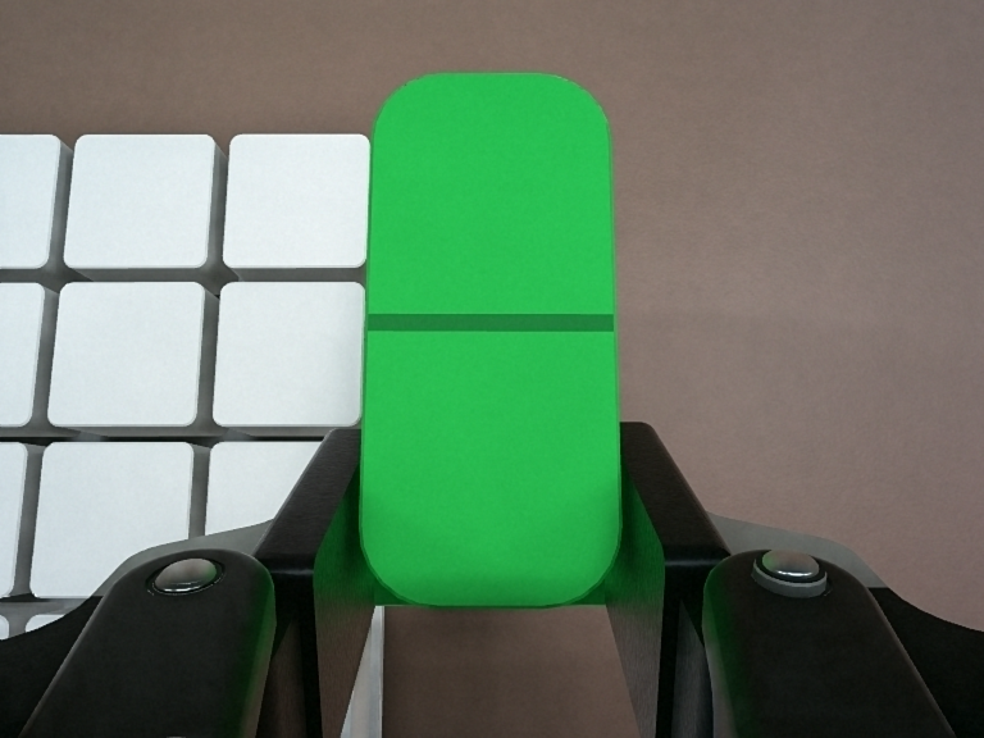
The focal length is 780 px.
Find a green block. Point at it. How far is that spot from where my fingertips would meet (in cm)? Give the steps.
Where the fingertips would meet: pixel (490, 498), depth ≈ 10.3 cm
Green block: pixel (449, 525), depth ≈ 7.9 cm
Forward = object depth - fingertip depth = 7.9 - 10.3 = -2.4 cm
Right of the fingertips ≈ -0.4 cm
Down from the fingertips ≈ -0.1 cm
Total distance = √(forward² + right² + down²) = √((-2.4)² + (-0.4)² + (-0.1)²) = 2.4 cm
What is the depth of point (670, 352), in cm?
17.9
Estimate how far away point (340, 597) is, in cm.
7.5
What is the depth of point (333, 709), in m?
0.072
